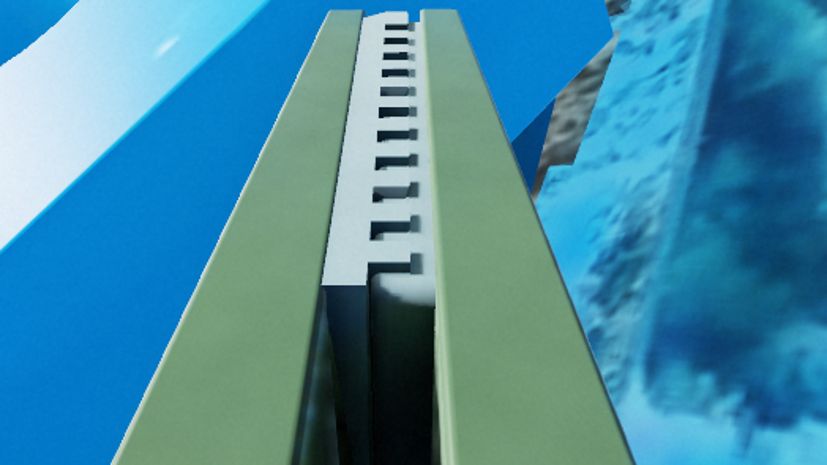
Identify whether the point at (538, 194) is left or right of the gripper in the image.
Right
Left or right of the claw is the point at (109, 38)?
Left
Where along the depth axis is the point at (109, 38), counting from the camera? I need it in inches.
Approximately 3.3 inches
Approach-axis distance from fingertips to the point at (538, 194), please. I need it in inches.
Approximately 3.3 inches
